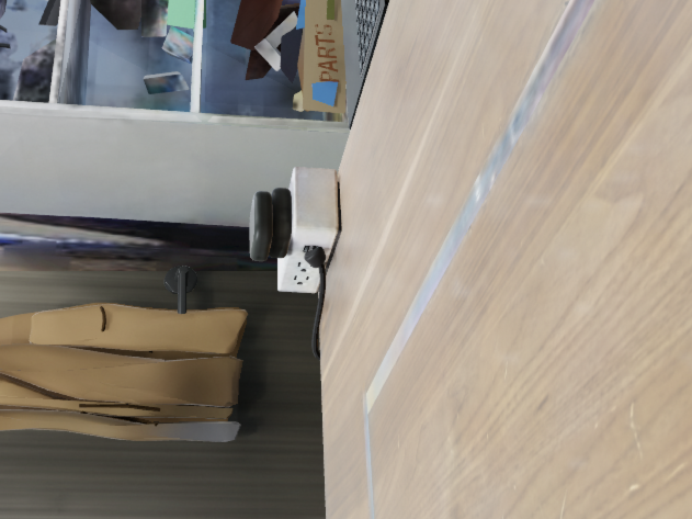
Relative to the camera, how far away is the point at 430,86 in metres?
0.65

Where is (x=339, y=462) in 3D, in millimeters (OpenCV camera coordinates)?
(-6, 188, 915)

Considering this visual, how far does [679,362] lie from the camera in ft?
1.05

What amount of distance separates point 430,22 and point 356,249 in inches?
10.59

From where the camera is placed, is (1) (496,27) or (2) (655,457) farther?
(1) (496,27)

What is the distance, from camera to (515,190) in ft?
1.57

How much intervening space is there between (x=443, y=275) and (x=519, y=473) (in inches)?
6.52

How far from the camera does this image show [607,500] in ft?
1.21

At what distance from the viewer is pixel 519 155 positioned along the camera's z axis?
476 mm

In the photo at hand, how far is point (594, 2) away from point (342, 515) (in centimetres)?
59.9

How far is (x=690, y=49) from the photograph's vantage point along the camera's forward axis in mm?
324

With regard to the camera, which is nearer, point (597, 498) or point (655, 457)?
point (655, 457)

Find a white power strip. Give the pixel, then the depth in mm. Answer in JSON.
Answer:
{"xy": [314, 219], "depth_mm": 952}

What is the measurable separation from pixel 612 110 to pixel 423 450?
30.6 centimetres

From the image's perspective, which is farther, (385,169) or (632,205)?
(385,169)

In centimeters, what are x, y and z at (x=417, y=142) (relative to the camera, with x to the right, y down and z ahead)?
(4.8, -8.0, 67.5)

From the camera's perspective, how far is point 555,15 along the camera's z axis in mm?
438

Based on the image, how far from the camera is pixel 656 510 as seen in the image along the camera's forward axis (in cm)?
33.2
